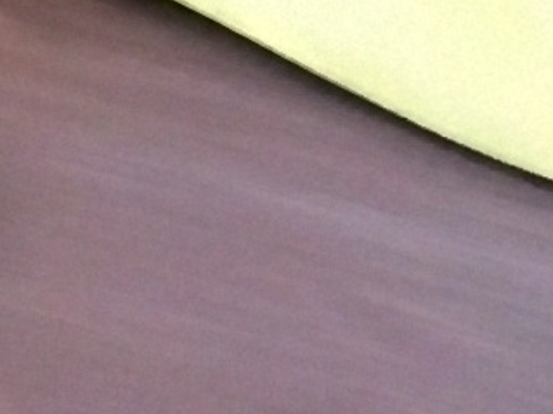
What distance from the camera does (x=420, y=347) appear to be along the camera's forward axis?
1.511ft

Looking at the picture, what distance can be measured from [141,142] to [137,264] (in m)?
0.024

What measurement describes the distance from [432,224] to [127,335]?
55 millimetres

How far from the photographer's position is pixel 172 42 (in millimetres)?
492

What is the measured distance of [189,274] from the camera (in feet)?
1.509

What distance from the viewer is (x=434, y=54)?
49.1 cm

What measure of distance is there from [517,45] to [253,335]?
72 millimetres

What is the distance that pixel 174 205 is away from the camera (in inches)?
18.45

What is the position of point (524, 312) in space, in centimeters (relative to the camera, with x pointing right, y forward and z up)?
(3.6, 47.0, -1.5)

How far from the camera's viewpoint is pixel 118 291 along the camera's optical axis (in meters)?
0.455

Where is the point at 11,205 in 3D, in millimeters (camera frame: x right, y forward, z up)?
(-38, 461, 0)

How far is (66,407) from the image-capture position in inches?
17.25

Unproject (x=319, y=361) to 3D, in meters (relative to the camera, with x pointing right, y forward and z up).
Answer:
(0.006, 0.454, -0.022)

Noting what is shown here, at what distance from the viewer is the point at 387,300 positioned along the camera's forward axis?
46.5 cm

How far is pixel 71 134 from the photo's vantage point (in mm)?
474
